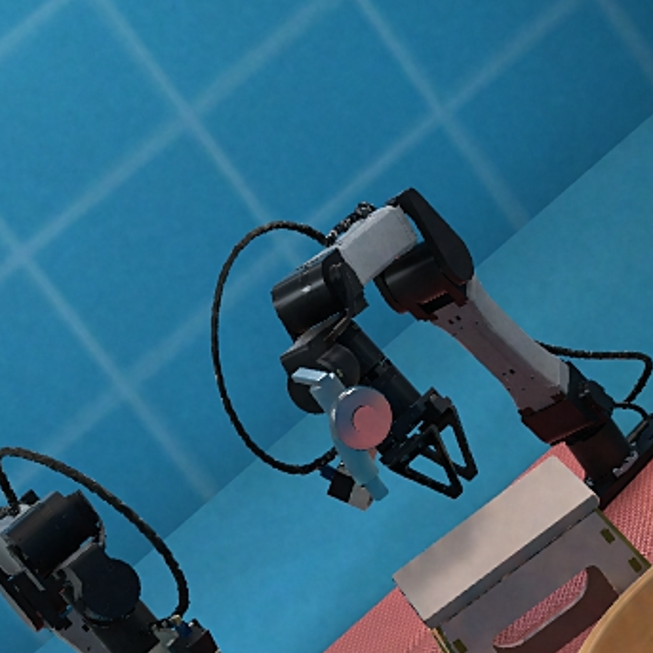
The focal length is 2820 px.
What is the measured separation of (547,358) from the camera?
10.568 ft

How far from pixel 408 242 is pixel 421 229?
25 millimetres

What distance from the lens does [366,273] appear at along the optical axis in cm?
297.1

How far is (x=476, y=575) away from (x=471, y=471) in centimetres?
20.1

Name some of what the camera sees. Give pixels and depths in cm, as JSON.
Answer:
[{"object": "folding stool", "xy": [556, 522], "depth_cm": 276.8}, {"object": "tap", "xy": [355, 429], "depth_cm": 216.4}]

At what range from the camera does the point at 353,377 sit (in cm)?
285.4

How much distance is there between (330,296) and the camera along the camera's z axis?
2.872m

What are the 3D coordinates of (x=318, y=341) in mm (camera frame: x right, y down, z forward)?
(-8, 15, 2844)

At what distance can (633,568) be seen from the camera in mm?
2781

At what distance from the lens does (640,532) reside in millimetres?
3151

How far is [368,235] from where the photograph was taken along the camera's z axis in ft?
9.884

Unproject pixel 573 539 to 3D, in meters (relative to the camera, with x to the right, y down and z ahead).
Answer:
(0.244, 0.210, 2.772)

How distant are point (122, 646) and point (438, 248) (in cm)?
61.5

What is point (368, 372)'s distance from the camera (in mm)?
2899

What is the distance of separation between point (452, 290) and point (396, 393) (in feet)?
0.817
